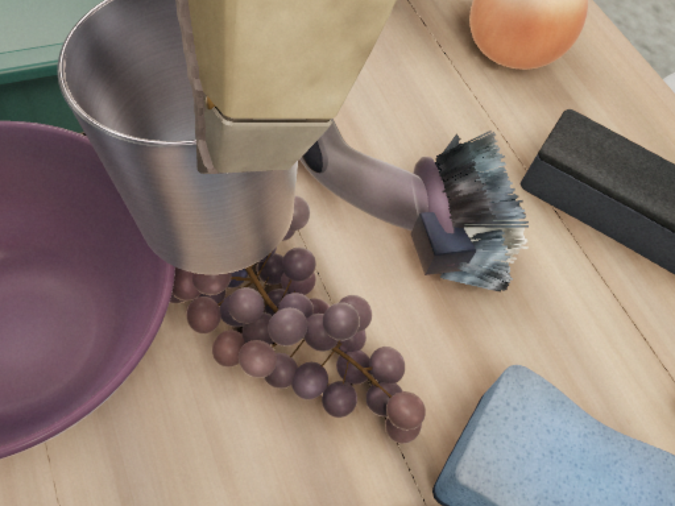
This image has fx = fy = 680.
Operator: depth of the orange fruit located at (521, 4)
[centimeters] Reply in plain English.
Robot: About 42.8 centimeters.
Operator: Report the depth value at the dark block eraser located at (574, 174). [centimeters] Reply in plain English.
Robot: I'd estimate 38.9 centimeters.
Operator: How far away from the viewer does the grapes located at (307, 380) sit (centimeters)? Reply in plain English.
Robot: Estimated at 31.7 centimeters.
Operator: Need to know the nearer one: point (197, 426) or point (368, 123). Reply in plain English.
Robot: Point (197, 426) is nearer.
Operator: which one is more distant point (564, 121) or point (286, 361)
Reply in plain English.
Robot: Farther: point (564, 121)
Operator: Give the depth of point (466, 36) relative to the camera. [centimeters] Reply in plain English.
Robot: Around 48.8 centimeters.
